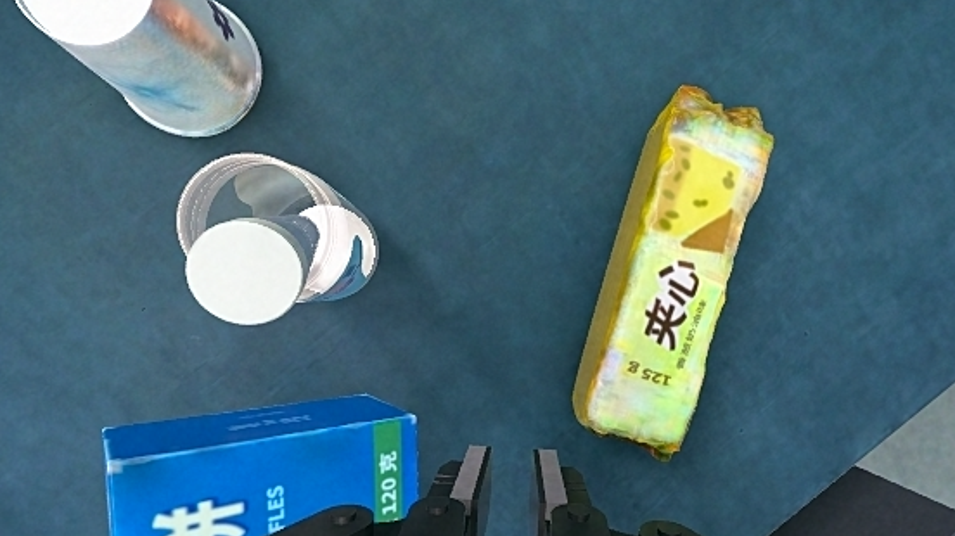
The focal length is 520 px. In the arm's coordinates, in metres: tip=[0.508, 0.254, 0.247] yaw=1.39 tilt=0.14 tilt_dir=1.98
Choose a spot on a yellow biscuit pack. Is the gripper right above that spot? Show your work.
Yellow biscuit pack: pixel (647, 313)
Spot straight below the gripper: (484, 383)
Error right in the picture ≈ 0.081 m
Error up in the picture ≈ 0.050 m
Picture right, in the arm's axes = (cos(yaw), sin(yaw)) = (cos(1.39), sin(1.39)) = (0.180, 0.984)
Picture up, in the arm's axes = (-sin(yaw), cos(yaw)) = (-0.984, 0.180)
Move = error right · picture right + error up · picture up = 0.081 · (0.180, 0.984) + 0.050 · (-0.984, 0.180) = (-0.035, 0.089) m
Target = tip + move = (0.508, 0.254) + (-0.035, 0.089) = (0.473, 0.343) m
Length of the move = √((-0.035)² + 0.089²) = 0.096 m
Lined up (within 0.02 m)? 0.096 ≥ 0.02, so no
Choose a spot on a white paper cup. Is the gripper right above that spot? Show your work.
White paper cup: pixel (170, 38)
Spot straight below the gripper: (484, 383)
Error right in the picture ≈ -0.146 m
Error up in the picture ≈ 0.156 m
Picture right, in the arm's axes = (cos(yaw), sin(yaw)) = (cos(1.39), sin(1.39)) = (0.180, 0.984)
Picture up, in the arm's axes = (-sin(yaw), cos(yaw)) = (-0.984, 0.180)
Move = error right · picture right + error up · picture up = -0.146 · (0.180, 0.984) + 0.156 · (-0.984, 0.180) = (-0.180, -0.116) m
Target = tip + move = (0.508, 0.254) + (-0.180, -0.116) = (0.328, 0.138) m
Length of the move = √((-0.180)² + (-0.116)²) = 0.214 m
Lined up (within 0.02 m)? 0.214 ≥ 0.02, so no
